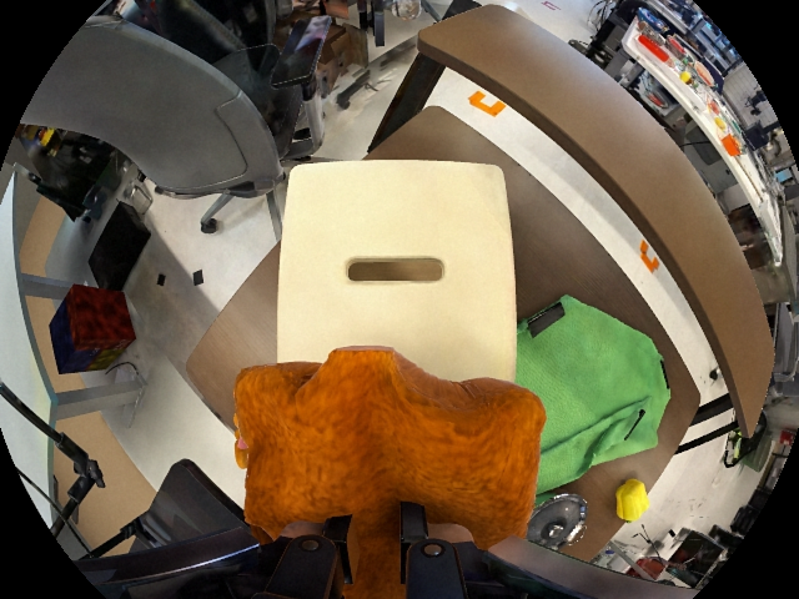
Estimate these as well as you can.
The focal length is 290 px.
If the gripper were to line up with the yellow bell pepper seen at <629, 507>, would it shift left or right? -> Pretty sure it's right.
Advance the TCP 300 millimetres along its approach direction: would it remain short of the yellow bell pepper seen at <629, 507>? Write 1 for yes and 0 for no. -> 0
